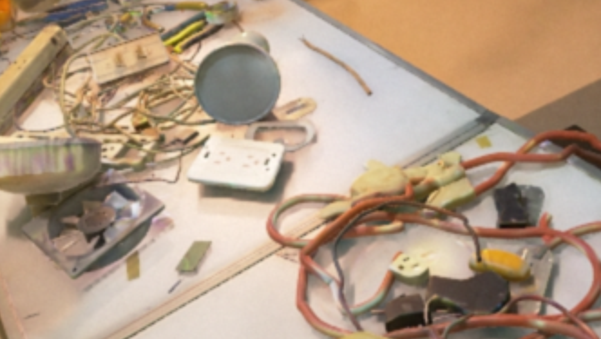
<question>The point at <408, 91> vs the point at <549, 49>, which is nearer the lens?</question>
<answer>the point at <408, 91></answer>
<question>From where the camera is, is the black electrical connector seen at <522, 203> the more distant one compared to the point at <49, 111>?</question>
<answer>no</answer>
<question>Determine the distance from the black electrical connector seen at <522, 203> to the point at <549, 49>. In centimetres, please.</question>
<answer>about 173.3 cm</answer>
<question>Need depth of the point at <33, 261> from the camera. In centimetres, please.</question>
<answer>about 86.7 cm</answer>
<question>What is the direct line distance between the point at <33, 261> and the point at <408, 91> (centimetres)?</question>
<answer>about 49.9 cm</answer>
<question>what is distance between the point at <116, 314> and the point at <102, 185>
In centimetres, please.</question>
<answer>about 18.1 cm</answer>
